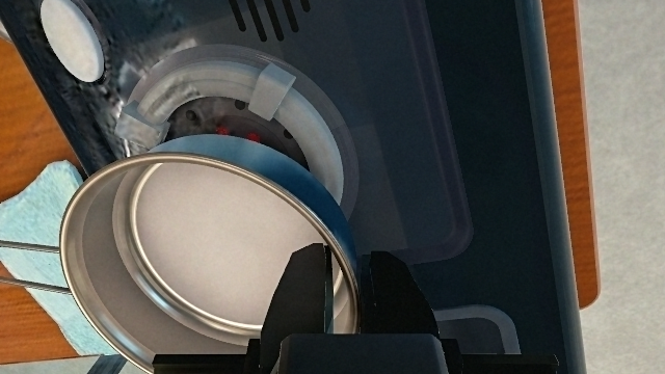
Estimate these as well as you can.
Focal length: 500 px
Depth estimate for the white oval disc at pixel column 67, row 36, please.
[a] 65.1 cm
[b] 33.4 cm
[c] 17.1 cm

c

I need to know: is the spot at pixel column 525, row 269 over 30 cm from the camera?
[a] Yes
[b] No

b

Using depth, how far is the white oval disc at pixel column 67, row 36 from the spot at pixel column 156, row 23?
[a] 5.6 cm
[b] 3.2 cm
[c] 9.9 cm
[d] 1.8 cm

b

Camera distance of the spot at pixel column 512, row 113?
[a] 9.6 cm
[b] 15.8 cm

b

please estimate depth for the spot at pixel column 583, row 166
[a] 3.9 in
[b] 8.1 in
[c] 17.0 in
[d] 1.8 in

b

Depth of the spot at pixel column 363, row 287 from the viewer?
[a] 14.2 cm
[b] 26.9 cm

a

